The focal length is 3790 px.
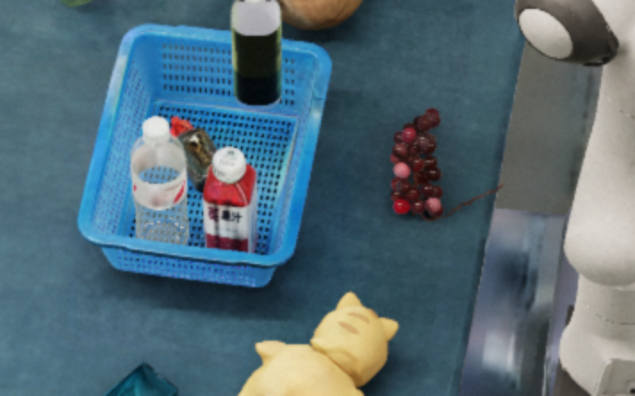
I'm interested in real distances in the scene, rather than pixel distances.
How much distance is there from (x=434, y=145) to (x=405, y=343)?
26.0 cm

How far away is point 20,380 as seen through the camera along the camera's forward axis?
4.53m

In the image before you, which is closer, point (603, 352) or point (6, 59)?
point (603, 352)

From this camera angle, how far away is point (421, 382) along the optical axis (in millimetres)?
4528

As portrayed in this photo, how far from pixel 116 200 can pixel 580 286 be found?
2.011 ft

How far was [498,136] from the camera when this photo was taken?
4747mm

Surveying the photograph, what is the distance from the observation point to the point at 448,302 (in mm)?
4597

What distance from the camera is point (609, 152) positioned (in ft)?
13.60

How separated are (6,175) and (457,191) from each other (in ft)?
1.84

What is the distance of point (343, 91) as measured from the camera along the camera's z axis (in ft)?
15.72

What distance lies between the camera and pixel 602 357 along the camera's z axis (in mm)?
4431

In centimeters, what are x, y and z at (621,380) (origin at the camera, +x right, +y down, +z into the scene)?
(35.7, 21.5, 446.0)

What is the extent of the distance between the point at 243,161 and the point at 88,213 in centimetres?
20.6

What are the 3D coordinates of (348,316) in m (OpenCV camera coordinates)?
(0.037, 0.140, 4.468)

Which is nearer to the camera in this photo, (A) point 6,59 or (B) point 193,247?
(B) point 193,247

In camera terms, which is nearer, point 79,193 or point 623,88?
point 623,88

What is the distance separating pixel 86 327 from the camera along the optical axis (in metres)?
4.58
